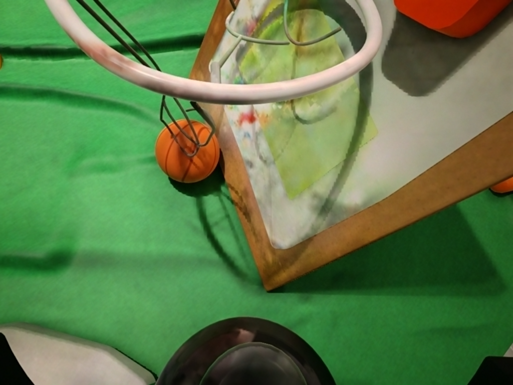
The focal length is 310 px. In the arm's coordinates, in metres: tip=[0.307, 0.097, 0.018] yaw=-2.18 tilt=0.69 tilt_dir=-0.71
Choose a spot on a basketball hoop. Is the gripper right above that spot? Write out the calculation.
Basketball hoop: pixel (341, 175)
Spot straight below the gripper: (235, 366)
Error right in the picture ≈ 0.056 m
Error up in the picture ≈ 0.116 m
Picture right, in the arm's axes = (cos(yaw), sin(yaw)) = (cos(-2.18), sin(-2.18)) = (-0.572, -0.820)
Picture up, in the arm's axes = (-sin(yaw), cos(yaw)) = (0.820, -0.572)
Move = error right * picture right + error up * picture up = 0.056 * (-0.572, -0.820) + 0.116 * (0.820, -0.572) = (0.063, -0.112) m
Target = tip + move = (0.307, 0.097) + (0.063, -0.112) = (0.370, -0.015) m
Distance to move = sqrt(0.063^2 + (-0.112)^2) = 0.129 m
Lined up (within 0.02 m)? 0.129 >= 0.02, so no
